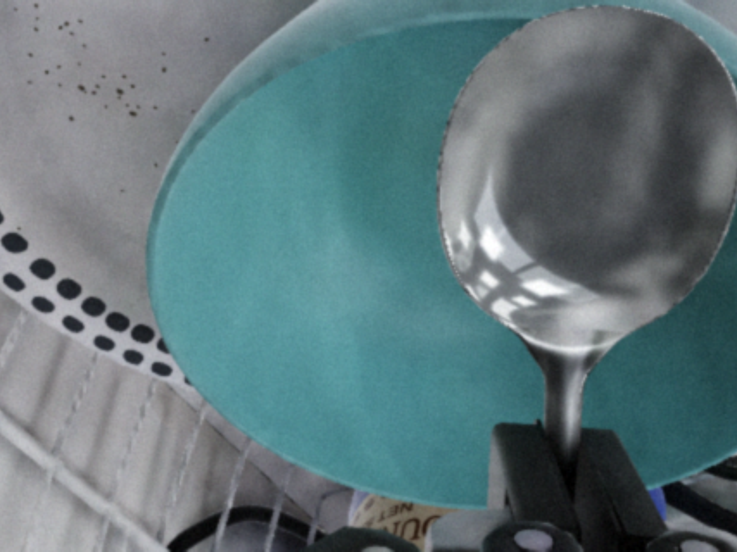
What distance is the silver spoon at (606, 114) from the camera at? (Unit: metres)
Looks like 0.149 metres.
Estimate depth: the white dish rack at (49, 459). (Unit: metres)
I'd say 0.417 metres.
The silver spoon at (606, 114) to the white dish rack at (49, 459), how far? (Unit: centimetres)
I'd say 32.6 centimetres.
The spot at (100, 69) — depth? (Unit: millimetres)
It's about 302 millimetres away.
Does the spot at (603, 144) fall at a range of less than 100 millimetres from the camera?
No
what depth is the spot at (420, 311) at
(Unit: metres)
Around 0.341 metres.
